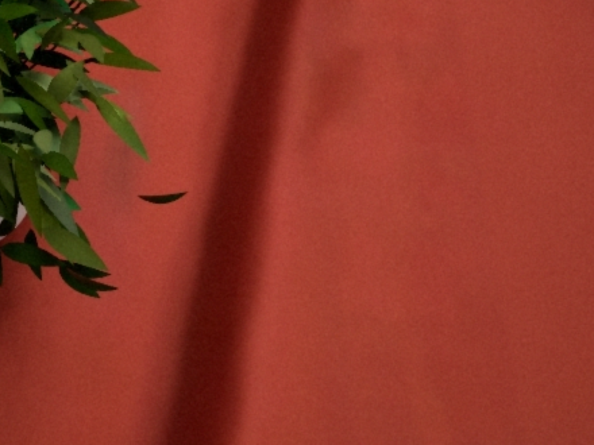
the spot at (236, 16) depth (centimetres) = 48.0
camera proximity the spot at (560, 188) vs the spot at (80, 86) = spot at (80, 86)
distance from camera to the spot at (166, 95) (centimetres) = 45.2
